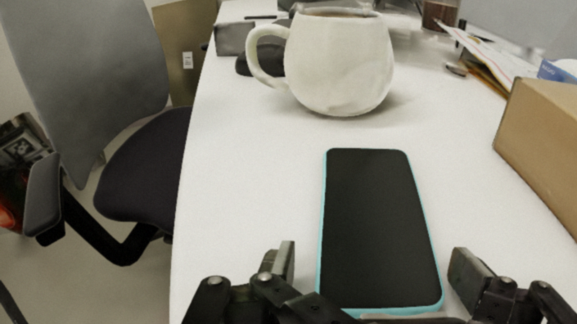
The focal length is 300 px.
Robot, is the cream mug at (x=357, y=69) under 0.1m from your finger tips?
No.

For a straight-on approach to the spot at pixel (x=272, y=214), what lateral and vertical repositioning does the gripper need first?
That's 0.063m to the left and 0.010m up.

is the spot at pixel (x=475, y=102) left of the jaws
No.

